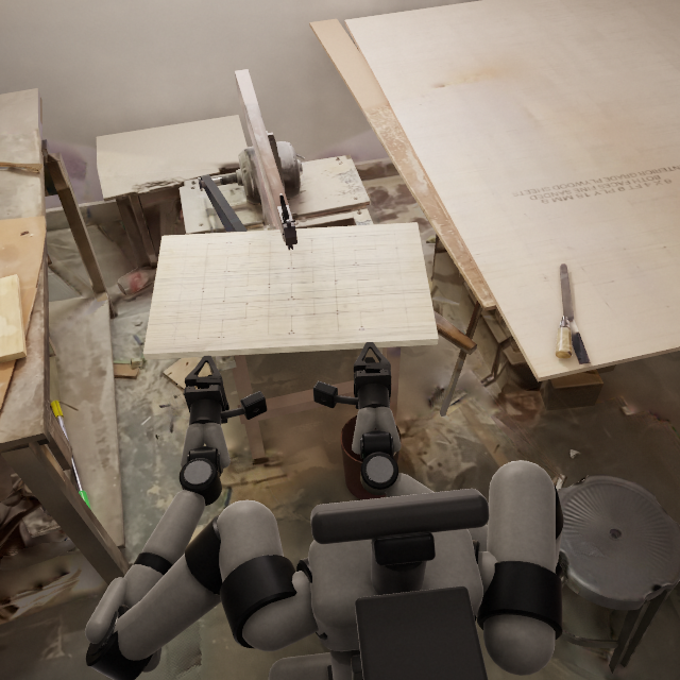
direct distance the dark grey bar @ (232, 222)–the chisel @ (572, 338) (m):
0.87
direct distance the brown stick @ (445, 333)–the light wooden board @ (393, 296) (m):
0.24
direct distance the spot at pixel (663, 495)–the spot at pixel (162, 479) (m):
1.50
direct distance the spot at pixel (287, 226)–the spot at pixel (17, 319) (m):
0.66
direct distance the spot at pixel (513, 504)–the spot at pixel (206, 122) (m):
2.19
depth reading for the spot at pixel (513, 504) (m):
0.87
